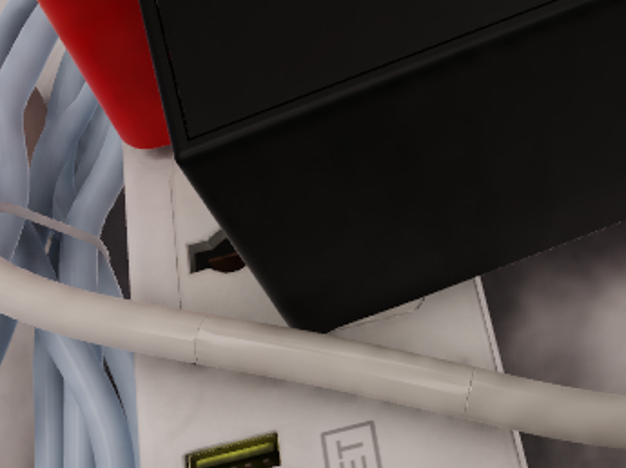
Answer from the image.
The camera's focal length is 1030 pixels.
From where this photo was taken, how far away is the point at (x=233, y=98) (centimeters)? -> 10.9 cm
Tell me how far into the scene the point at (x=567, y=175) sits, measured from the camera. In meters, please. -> 0.124 m
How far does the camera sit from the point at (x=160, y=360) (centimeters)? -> 14.6 cm
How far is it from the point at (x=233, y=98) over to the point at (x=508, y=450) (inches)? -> 2.2 in
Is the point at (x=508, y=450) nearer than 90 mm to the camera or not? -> No
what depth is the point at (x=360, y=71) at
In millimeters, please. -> 106 mm
